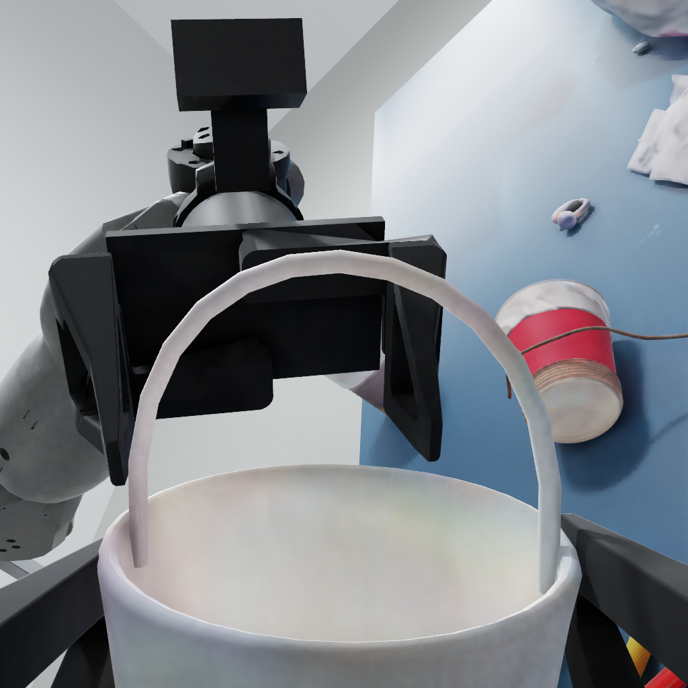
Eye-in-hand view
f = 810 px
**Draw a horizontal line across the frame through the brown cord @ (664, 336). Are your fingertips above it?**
no

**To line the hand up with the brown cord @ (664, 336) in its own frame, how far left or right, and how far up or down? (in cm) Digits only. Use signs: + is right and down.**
(17.2, 6.8)

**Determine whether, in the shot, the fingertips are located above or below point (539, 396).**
below

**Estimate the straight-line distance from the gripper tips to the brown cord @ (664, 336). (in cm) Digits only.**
34.4

